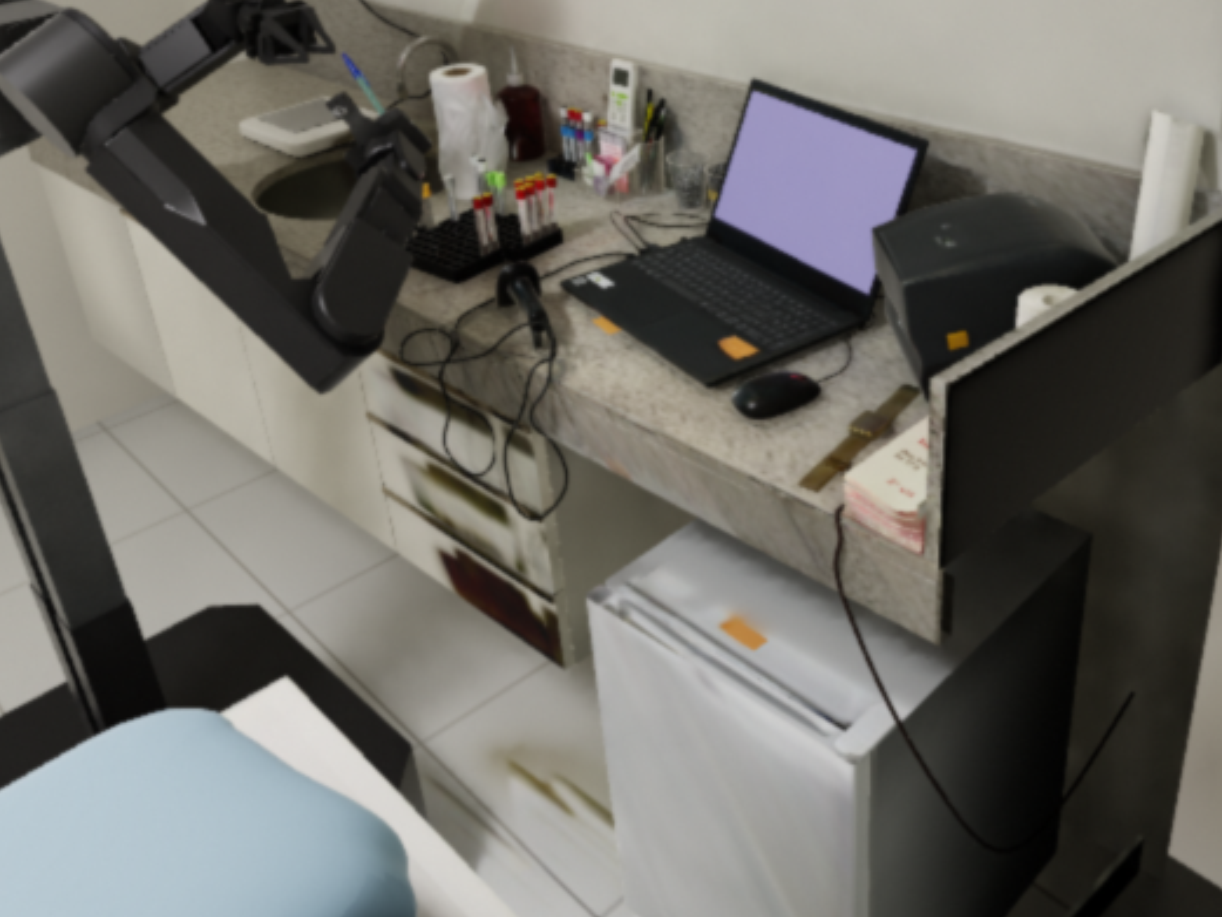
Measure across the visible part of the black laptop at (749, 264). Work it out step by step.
Physical size ≈ 41.7 cm
Edge pixels: (662, 358), (882, 124)
Apparent size = √((882 - 662)² + (358 - 124)²) = 321 px
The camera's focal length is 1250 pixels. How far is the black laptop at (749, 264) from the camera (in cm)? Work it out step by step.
Depth = focal length · physical size / apparent size = 1250 · 41.7 / 321 = 162.4 cm
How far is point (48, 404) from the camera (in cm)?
151.9
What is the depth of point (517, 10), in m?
2.207
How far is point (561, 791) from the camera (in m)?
2.122
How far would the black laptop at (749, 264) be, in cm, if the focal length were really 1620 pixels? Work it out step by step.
Depth = focal length · physical size / apparent size = 1620 · 41.7 / 321 = 210.4 cm
